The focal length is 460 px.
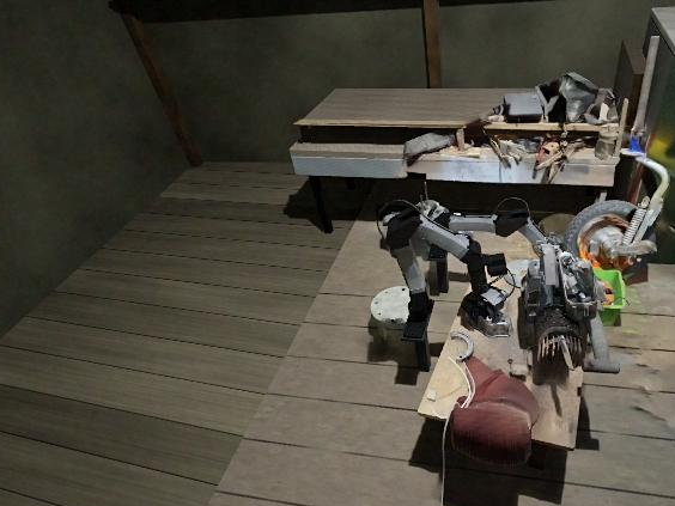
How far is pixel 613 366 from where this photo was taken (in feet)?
3.607

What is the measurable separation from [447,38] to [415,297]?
1.782 metres

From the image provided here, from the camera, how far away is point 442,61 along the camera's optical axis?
2700 mm

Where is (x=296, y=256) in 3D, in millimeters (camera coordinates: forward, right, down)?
(2583, -192, 38)

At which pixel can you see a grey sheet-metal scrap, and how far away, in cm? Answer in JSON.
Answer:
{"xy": [569, 93], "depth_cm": 176.0}

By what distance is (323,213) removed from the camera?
8.561 ft

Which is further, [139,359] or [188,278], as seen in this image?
[188,278]

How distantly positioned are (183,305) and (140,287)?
1.133 ft

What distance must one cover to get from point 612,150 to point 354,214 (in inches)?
57.22

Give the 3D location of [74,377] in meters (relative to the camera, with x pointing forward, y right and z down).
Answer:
(2.232, -1.112, 0.570)

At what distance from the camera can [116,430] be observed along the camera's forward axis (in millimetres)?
1929

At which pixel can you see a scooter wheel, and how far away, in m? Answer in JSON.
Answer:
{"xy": [622, 250], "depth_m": 1.690}

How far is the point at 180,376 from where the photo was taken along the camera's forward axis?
2.078m

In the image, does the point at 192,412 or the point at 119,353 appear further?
the point at 119,353

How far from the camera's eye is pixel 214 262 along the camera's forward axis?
2708mm

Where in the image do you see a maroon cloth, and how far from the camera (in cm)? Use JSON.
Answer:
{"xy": [512, 403], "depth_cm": 118.9}

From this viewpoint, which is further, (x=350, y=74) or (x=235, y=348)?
(x=350, y=74)

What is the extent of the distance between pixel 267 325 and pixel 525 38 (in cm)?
203.4

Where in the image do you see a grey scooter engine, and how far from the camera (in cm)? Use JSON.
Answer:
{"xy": [553, 315], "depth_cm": 119.9}

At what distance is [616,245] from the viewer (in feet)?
5.865

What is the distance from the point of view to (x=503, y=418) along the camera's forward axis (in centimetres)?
111.8
